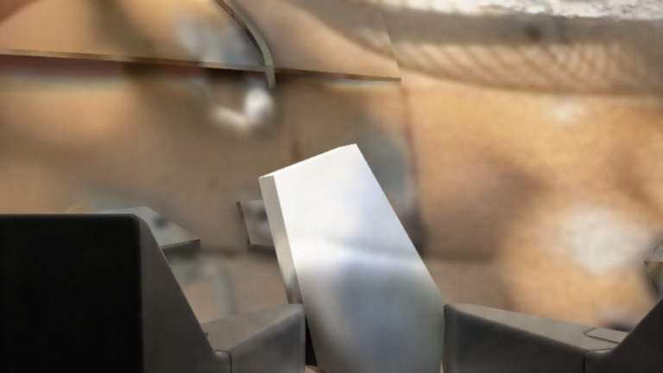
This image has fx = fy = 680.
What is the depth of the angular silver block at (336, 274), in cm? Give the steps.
Real size ~ 2.4 cm
Endpoints: (285, 289), (417, 252)
Size in the image = sqrt((417 - 285)**2 + (289 - 252)**2) = 137 px
Depth = focal length * real size / size in the image = 680 * 2.4 / 137 = 11.9 cm
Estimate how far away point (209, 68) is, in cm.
30.2
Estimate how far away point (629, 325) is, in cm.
24.9
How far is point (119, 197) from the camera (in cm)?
26.9
